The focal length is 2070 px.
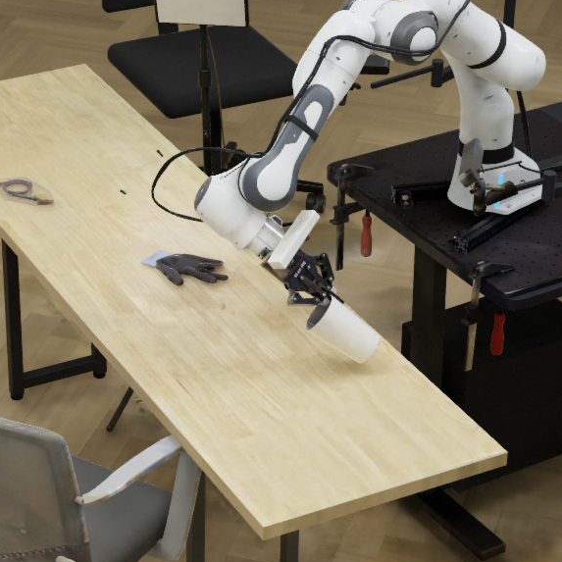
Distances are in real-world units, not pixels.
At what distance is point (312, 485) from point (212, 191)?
0.600m

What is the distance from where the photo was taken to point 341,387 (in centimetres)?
400.2

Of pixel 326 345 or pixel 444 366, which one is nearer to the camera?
pixel 326 345

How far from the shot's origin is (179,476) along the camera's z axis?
3.986m

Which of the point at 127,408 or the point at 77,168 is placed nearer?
the point at 77,168

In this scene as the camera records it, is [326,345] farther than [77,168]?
No

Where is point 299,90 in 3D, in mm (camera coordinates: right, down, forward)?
(35, -356, 3876)

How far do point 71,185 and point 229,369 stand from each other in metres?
0.847

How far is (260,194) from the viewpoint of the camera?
12.618ft

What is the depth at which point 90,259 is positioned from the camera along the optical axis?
441.2 centimetres

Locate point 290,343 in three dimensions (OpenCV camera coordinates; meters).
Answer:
(0.020, 0.125, 4.137)

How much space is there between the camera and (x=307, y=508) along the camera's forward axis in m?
3.660

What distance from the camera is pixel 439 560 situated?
4638 mm

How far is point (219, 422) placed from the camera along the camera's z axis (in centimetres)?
388.9

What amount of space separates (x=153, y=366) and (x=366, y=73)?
0.801 m

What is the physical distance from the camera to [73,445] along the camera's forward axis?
4996 millimetres

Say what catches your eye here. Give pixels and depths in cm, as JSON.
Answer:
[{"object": "black glove", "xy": [179, 265], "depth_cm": 437.2}, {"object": "white mug", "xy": [336, 326], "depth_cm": 397.6}]

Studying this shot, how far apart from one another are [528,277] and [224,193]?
0.692 m
